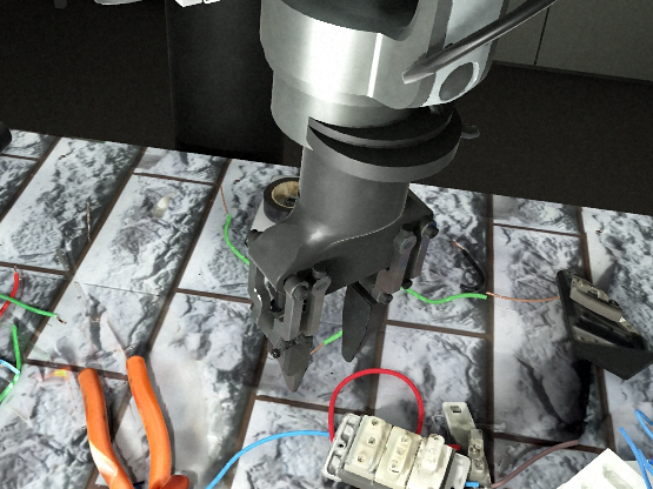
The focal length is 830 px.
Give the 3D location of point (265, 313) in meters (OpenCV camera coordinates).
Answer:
(-0.030, 0.034, 0.409)

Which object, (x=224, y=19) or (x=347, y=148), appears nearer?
(x=347, y=148)

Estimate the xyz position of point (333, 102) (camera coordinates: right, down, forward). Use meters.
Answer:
(0.003, -0.053, 0.307)

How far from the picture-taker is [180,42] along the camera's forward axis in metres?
0.844

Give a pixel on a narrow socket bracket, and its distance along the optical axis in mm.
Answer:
[460,436], 618 mm

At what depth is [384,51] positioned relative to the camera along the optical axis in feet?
0.919

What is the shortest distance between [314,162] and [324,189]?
0.012 meters

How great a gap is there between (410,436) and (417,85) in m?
0.361

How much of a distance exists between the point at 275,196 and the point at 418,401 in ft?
0.867

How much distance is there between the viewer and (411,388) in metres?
0.652

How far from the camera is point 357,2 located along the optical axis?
0.976ft

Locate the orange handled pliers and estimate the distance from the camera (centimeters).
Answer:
(164, 486), 56.1 centimeters

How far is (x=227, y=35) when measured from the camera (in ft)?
2.691

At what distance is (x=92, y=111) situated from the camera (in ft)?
7.448

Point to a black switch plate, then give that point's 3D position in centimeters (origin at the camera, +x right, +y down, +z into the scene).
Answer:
(619, 345), at (24.6, 8.5, 69.3)

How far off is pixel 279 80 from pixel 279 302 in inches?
5.21

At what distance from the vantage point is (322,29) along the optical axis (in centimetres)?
28.1

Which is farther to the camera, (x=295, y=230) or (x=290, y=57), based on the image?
(x=295, y=230)

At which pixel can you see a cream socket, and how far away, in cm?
(380,469), 56.5 cm

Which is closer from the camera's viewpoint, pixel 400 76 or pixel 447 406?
pixel 400 76

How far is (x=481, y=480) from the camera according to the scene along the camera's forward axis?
0.590 m
